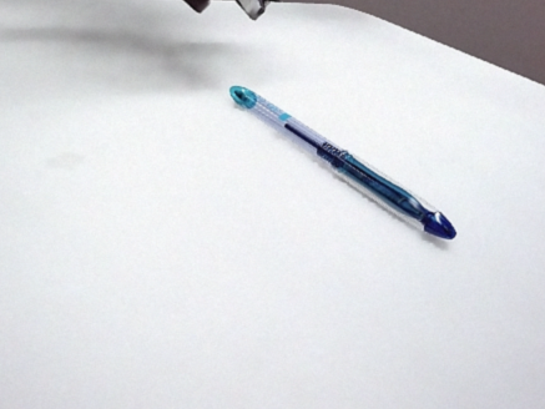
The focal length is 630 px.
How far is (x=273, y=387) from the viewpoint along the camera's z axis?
156 millimetres

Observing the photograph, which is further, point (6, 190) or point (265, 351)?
point (6, 190)

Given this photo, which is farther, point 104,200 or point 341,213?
point 341,213

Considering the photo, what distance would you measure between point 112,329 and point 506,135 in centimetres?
37.6

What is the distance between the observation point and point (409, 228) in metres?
0.267

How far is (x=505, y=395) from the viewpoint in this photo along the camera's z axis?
18.4 cm

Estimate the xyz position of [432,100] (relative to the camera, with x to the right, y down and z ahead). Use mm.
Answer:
(120, -78, 485)

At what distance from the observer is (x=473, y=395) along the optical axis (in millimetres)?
179

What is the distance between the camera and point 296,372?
6.46 inches

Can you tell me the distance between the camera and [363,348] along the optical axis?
183 mm

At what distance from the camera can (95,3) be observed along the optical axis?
0.440 m

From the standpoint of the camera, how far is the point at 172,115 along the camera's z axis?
0.298 metres

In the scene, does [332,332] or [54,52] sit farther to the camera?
[54,52]

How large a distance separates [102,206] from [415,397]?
115 millimetres

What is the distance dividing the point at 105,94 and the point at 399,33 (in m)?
0.508

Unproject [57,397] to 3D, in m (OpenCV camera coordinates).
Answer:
(-0.047, 0.042, 0.132)

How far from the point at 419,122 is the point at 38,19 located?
0.805 ft
